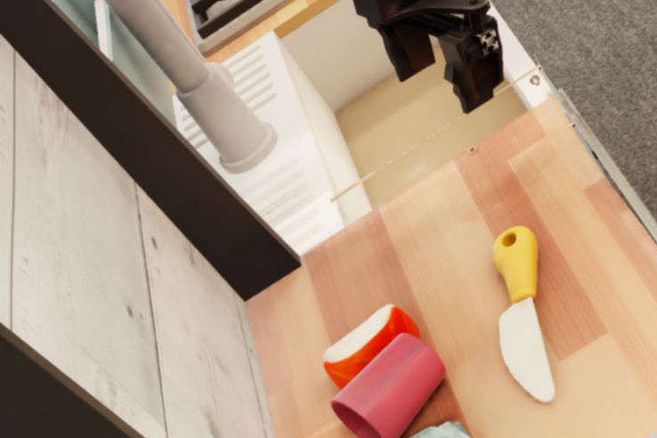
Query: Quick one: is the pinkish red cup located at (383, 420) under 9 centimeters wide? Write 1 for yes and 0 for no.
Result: 1
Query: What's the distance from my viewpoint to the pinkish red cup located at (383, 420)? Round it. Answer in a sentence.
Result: Its depth is about 68 centimeters.
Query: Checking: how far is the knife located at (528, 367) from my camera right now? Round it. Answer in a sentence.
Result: I'd estimate 68 centimeters.
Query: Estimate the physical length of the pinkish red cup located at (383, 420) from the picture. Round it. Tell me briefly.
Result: About 7 centimeters, I think.
